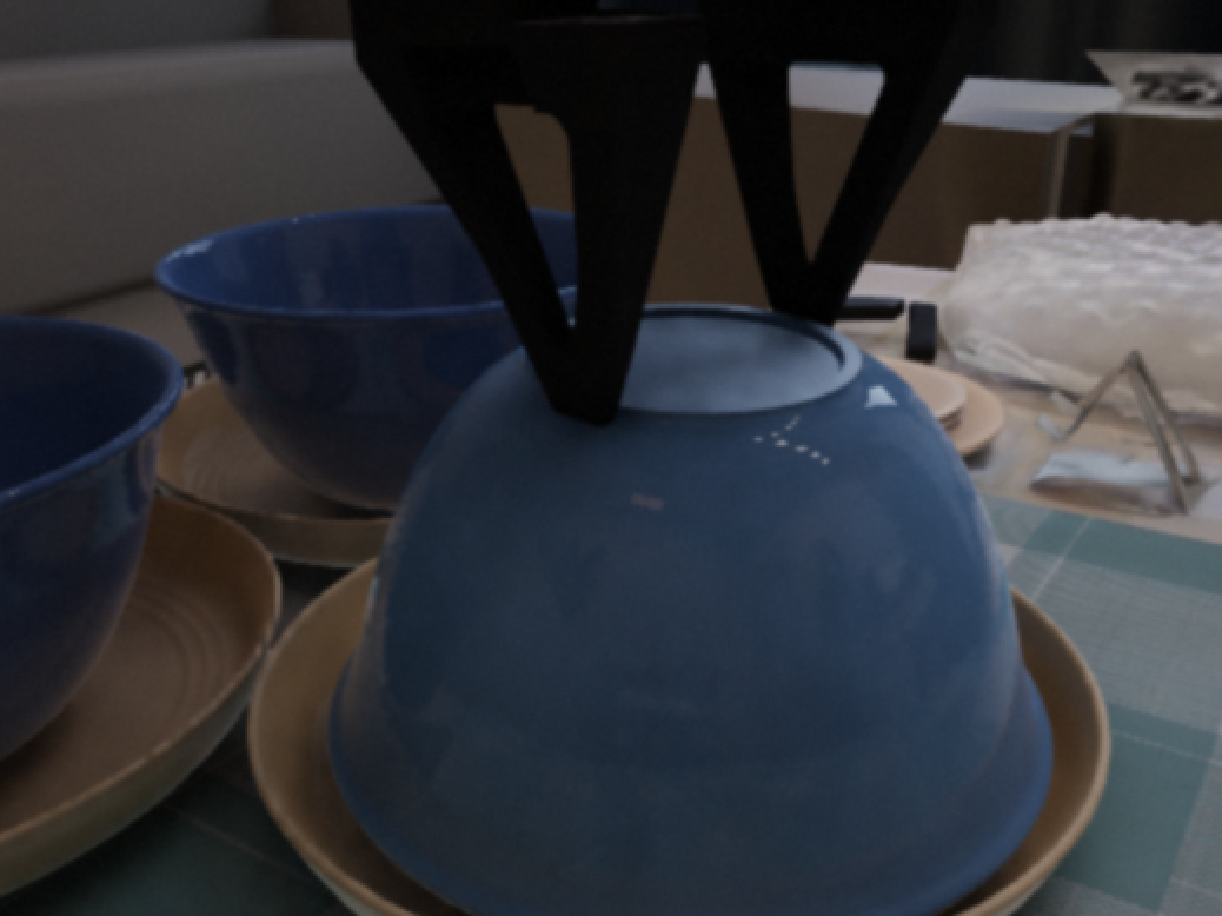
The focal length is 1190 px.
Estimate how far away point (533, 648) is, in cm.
21.7
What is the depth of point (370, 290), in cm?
49.3
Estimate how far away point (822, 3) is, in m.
0.25
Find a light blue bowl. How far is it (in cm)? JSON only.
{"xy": [749, 672], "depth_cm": 21.0}
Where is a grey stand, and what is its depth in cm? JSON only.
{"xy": [1147, 474], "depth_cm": 66.7}
